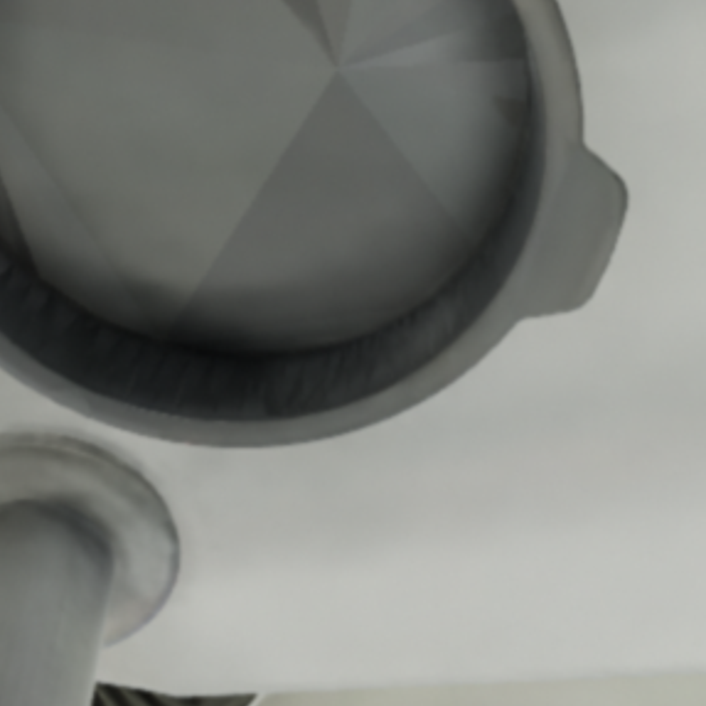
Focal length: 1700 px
Which is farther from the spot the photo was taken from, the spot at pixel (151, 348) or the spot at pixel (495, 480)?
=> The spot at pixel (495, 480)
Looking at this photo, what's the depth of the spot at pixel (20, 569)?
=> ~0.256 m
Checking: how far is the spot at pixel (8, 522) from my camera right now?
=> ~0.266 m
